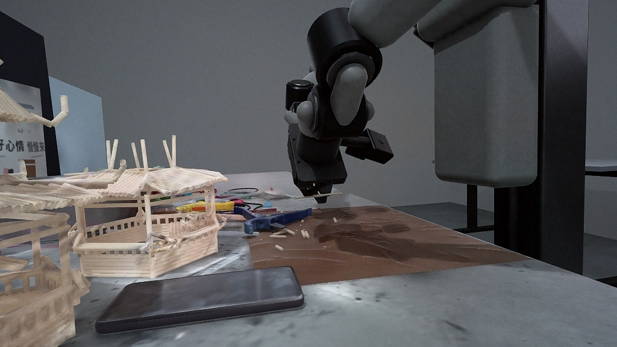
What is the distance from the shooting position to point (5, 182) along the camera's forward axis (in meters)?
0.228

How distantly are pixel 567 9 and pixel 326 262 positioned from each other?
23.68 inches

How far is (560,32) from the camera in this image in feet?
1.800

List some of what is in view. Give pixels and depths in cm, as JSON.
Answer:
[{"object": "unfinished stick pavilion", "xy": [195, 181], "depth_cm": 39.6}, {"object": "yellow hot glue gun", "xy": [226, 207], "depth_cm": 75.0}, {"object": "tall stick pavilion", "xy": [53, 312], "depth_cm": 22.2}, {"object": "blue pipe cutter", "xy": [270, 219], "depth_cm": 54.4}, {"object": "black phone", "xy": [166, 309], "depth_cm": 26.3}]

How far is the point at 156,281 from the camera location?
0.324m

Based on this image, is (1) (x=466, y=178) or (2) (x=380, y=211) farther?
(2) (x=380, y=211)

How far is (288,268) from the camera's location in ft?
1.131

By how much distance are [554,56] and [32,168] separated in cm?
121.2

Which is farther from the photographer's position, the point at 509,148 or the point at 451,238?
the point at 509,148

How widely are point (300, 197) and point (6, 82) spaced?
0.816 meters

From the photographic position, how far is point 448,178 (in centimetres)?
61.4

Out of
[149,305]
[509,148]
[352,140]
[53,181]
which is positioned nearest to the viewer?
[53,181]

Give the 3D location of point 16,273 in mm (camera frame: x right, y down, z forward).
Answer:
(-258, 88, 281)

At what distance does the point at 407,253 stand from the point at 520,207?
0.342 m

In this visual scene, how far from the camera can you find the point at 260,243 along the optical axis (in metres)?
0.479

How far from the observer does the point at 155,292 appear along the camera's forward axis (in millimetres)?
298

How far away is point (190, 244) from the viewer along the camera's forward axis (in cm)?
41.0

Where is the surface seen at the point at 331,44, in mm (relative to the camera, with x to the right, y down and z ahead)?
(20, -113, 279)
